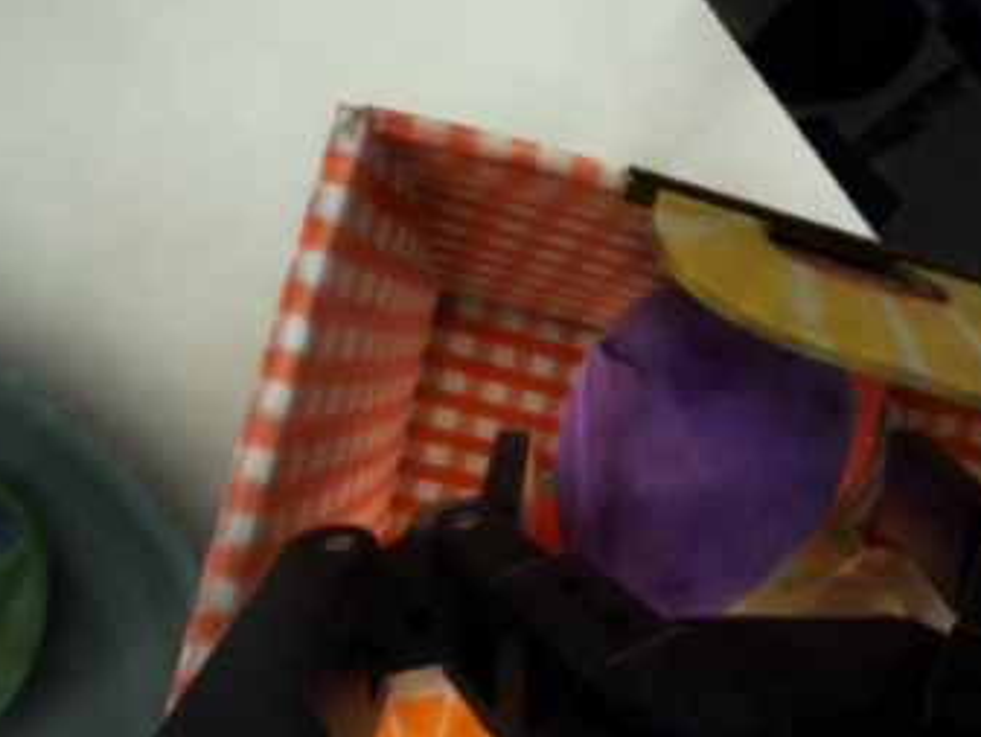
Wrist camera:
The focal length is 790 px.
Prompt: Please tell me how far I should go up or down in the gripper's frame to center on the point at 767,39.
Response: Move 111 mm up.

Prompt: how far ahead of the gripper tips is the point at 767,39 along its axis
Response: 265 mm along the approach axis.

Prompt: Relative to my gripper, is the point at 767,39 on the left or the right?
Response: My answer: right.

